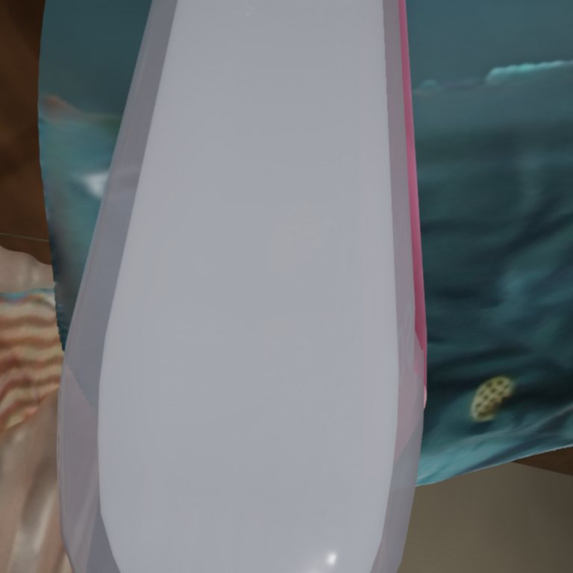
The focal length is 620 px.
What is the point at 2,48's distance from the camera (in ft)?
2.427

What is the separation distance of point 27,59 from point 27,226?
373 millimetres

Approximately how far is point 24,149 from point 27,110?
0.082 meters

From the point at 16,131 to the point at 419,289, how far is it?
0.909 meters

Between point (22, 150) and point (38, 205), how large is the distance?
132mm

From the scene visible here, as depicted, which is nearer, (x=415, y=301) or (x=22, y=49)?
(x=415, y=301)

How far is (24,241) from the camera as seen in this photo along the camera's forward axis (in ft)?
3.603

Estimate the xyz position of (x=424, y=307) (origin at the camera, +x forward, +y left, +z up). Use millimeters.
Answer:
(71, -16, -2)

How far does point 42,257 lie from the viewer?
1144mm

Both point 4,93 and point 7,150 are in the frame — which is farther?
point 7,150

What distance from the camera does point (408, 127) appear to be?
0.080 metres

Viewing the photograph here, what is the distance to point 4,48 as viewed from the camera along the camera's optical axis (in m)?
0.741

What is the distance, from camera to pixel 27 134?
2.841 ft

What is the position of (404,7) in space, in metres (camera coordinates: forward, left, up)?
(0.096, -0.018, 0.043)

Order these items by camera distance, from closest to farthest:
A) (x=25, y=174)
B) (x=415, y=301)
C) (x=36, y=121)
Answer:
(x=415, y=301)
(x=36, y=121)
(x=25, y=174)

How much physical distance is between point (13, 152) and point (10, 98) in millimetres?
109

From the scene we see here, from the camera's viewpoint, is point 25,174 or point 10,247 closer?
point 25,174

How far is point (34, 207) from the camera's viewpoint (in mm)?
1012

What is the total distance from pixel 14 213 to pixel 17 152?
0.161m

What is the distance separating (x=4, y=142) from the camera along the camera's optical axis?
880mm

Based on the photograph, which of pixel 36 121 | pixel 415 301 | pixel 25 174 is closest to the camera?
pixel 415 301

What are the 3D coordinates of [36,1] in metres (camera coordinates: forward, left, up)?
(0.685, 0.276, 0.315)

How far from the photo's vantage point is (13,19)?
705mm
